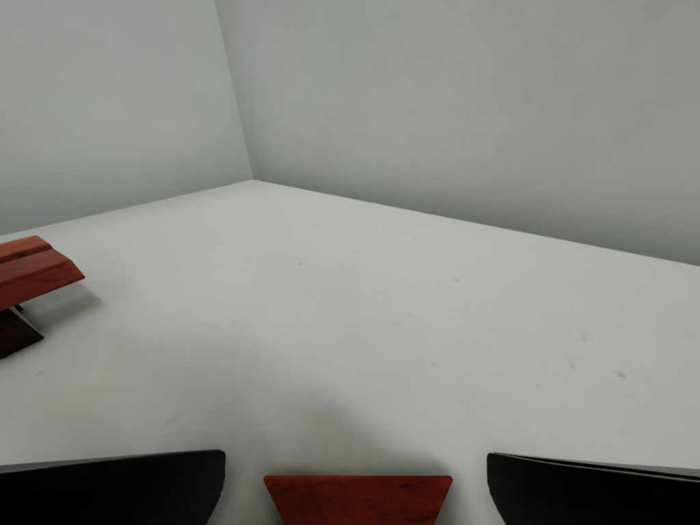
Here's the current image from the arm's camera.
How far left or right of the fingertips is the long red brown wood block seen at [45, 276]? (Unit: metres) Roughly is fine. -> 0.18 m left.
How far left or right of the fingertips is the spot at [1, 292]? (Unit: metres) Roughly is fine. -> 0.19 m left.
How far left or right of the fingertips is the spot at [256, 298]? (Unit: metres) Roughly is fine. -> 0.08 m left.
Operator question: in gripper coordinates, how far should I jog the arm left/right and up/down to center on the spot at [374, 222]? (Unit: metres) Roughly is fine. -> 0.03 m right, 0.10 m up.
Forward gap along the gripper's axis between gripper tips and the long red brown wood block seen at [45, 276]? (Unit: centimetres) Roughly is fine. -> Approx. 6 cm.
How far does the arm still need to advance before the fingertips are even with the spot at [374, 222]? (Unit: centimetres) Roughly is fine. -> Approx. 24 cm.
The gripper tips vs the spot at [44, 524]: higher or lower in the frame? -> Higher.
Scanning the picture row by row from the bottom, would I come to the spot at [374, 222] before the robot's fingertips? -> No.
